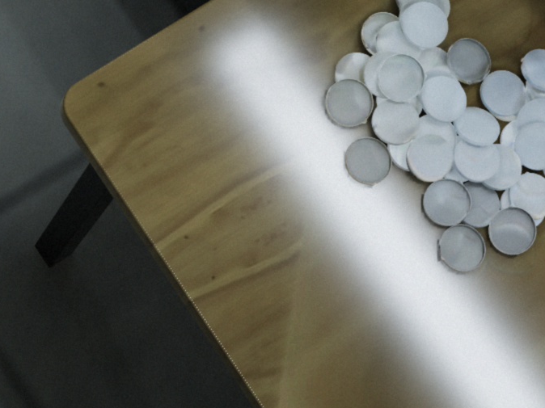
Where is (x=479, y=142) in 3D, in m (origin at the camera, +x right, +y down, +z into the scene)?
(0.235, -0.070, 2.396)

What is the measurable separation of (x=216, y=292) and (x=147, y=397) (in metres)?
0.753

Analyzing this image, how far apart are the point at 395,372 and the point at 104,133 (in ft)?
1.364

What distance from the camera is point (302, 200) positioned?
2.358m

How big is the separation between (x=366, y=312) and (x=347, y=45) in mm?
311

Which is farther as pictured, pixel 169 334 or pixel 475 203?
pixel 169 334

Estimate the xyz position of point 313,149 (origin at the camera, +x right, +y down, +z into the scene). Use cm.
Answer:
(4.6, -6.1, 237.5)

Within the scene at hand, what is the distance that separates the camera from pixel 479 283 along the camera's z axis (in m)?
2.387

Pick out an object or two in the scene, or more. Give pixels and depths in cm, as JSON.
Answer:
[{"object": "white plastic lid", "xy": [537, 72], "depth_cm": 245.0}]

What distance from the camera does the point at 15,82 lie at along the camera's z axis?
10.139 feet

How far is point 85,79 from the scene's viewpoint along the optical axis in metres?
2.327

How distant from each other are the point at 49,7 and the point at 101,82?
2.712ft

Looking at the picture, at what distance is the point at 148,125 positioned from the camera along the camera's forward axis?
2.333 m

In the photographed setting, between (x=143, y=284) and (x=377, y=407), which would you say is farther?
(x=143, y=284)

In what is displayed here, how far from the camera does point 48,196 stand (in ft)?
10.046

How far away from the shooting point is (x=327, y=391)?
2313 millimetres

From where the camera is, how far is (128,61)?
2.345 m
